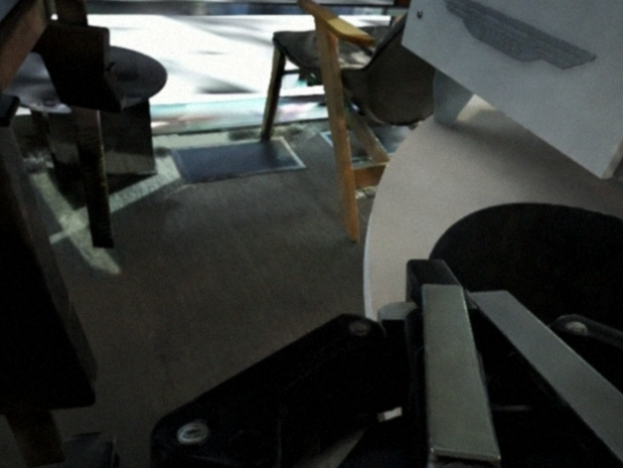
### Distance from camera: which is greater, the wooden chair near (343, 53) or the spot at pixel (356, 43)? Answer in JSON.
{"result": "wooden chair near (343, 53)"}

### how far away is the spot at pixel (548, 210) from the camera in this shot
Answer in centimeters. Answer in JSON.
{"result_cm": 23.3}

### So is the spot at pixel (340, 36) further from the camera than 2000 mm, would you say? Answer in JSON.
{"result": false}

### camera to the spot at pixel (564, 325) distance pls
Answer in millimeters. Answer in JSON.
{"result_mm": 120}

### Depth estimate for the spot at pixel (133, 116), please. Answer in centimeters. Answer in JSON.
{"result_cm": 158.2}

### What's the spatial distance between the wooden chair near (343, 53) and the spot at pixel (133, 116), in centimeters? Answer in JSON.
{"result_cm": 69.2}

